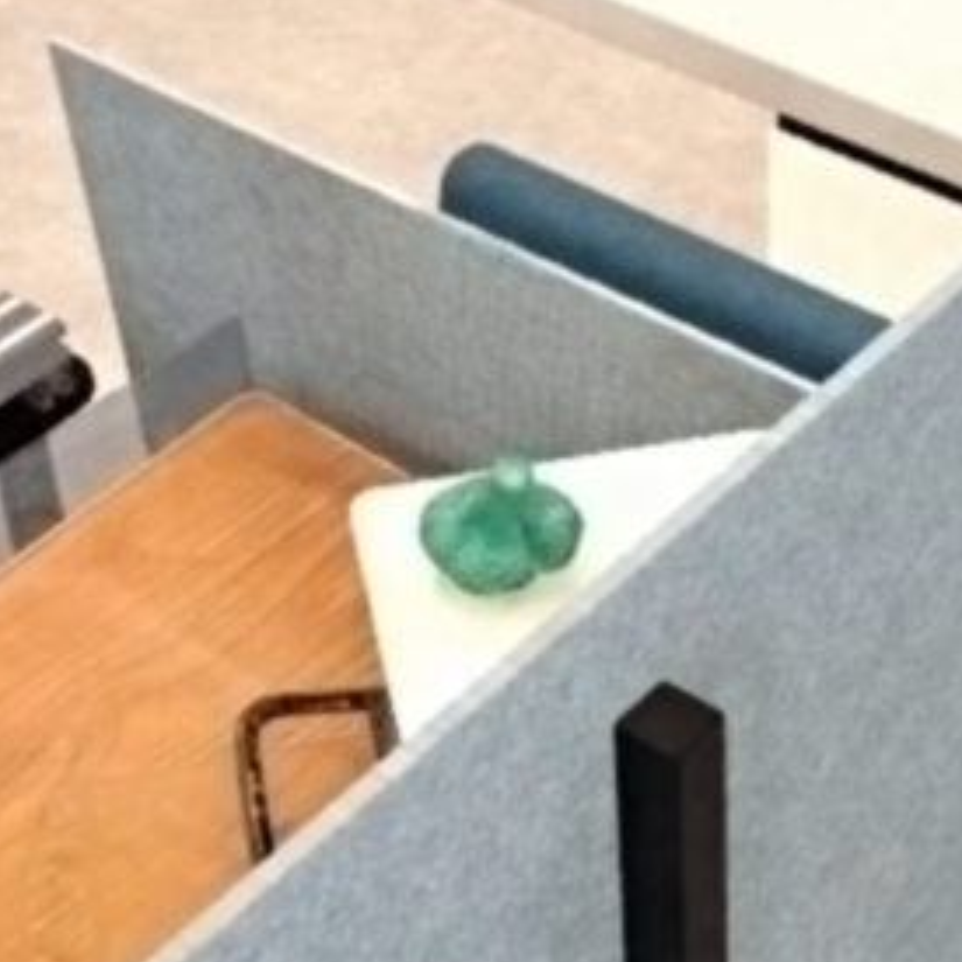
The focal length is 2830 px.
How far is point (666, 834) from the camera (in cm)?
71.9
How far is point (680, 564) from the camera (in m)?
0.706
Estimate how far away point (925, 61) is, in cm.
133.7
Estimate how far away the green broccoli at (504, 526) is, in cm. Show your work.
Actual size ~ 5.1 cm
Edges: (433, 565), (566, 494)
Apparent size = sqrt((566 - 433)**2 + (565 - 494)**2) = 151 px
Distance = focal length * actual size / apparent size = 2830 * 5.1 / 151 = 95.6 cm
